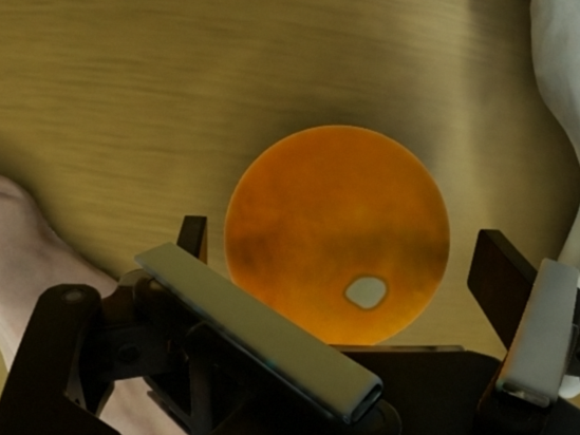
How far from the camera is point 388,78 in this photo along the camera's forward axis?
0.19m

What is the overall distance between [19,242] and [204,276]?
0.11 metres

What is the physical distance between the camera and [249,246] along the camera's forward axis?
150mm

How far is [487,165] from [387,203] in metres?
0.08

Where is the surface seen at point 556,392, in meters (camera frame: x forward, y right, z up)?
(0.076, 0.044, -0.028)

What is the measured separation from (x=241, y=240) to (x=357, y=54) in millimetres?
81

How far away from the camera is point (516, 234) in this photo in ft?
0.70

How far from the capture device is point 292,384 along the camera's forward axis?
0.08 meters

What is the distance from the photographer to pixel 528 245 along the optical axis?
21.6cm

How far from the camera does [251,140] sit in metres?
0.19

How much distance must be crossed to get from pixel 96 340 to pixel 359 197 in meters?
0.08

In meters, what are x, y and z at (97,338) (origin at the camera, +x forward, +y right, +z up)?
(0.105, -0.041, -0.025)

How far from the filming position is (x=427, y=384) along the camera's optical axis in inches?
3.59

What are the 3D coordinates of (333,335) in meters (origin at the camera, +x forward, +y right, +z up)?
(0.154, 0.013, -0.035)

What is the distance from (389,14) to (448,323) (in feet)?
0.44

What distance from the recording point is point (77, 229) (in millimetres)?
198

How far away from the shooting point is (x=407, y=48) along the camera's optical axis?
0.597 ft
